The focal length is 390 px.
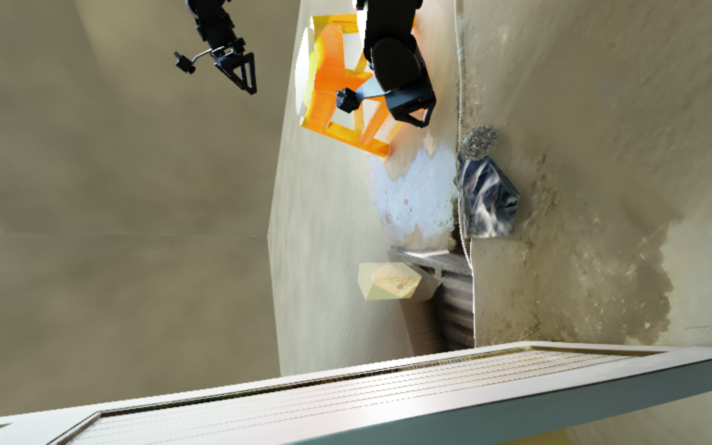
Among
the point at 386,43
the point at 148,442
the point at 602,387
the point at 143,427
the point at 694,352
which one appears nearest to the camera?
the point at 148,442

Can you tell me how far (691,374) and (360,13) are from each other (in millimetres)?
498

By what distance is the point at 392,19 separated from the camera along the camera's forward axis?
453mm

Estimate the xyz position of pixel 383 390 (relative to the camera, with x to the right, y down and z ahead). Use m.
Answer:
(0.027, 0.163, 0.376)

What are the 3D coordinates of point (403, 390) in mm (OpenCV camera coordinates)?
(45, 159, 365)

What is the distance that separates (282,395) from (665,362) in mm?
353

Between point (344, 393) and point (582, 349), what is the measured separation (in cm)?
31.6

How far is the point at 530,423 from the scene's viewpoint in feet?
0.830

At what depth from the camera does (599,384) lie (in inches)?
11.09

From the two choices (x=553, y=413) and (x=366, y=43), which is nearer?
(x=553, y=413)

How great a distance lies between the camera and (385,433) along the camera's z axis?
220 millimetres

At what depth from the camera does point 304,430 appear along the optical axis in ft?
0.729

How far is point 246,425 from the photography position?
283 millimetres

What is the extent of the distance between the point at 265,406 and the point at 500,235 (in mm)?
497

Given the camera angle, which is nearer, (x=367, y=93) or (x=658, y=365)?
(x=658, y=365)

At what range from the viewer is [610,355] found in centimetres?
45.2

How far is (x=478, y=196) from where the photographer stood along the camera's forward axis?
0.723 metres

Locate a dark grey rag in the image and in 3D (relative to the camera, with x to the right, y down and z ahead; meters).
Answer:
[479, 217], at (0.235, -0.010, 0.737)
